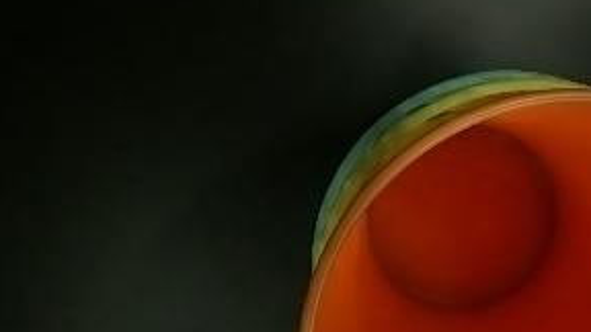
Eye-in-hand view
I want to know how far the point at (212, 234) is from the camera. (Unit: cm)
22.5 centimetres.
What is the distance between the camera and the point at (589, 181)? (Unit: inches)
5.8 inches.
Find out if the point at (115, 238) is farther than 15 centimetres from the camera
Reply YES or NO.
YES.
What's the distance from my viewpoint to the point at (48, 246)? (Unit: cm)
22.8 centimetres.
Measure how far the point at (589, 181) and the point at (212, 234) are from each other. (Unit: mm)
123 millimetres.
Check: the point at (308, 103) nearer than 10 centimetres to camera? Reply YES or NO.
NO.
